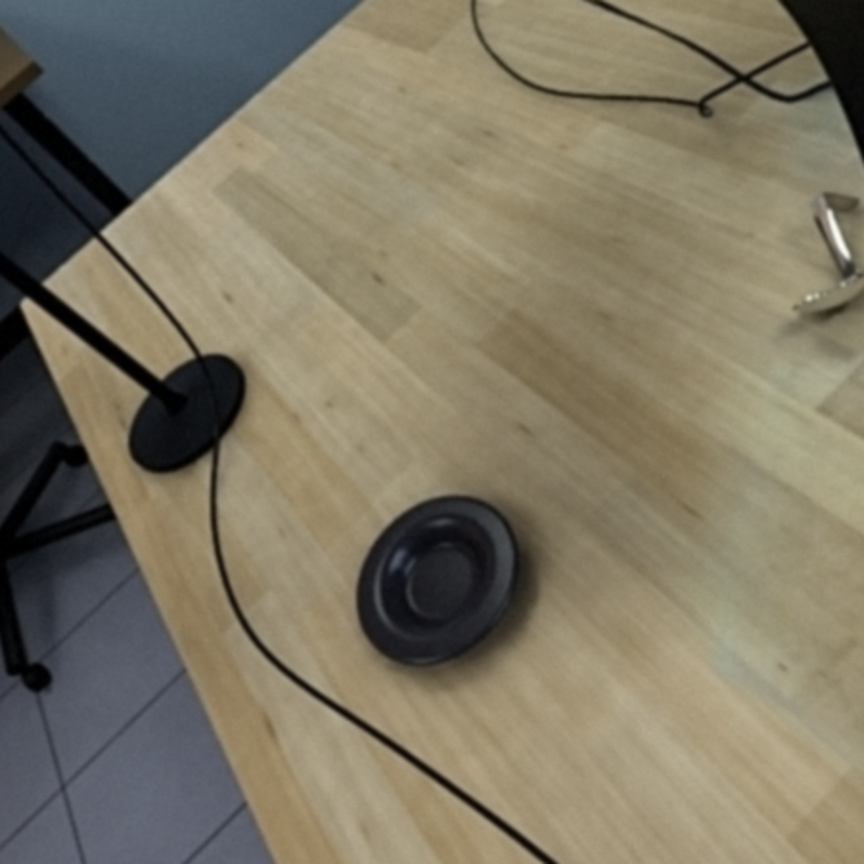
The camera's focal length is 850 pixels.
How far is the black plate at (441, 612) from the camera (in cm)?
49.9
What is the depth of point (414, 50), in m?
0.94
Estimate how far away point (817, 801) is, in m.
0.38
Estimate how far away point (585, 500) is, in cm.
51.6
